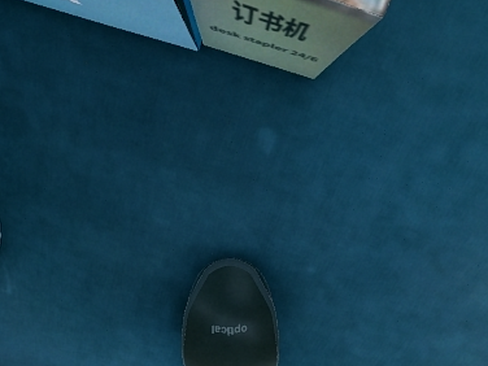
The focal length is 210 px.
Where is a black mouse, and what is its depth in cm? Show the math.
Location: (213, 314)
Endpoints: (183, 327), (277, 327)
Apparent span = 277 - 183 = 94 px
Real span: about 5.7 cm
Distance from the camera = focal length * real span / apparent span = 210 * 5.7 / 94 = 12.7 cm
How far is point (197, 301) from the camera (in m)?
0.129
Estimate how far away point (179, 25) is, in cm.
8.9
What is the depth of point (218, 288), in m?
0.128
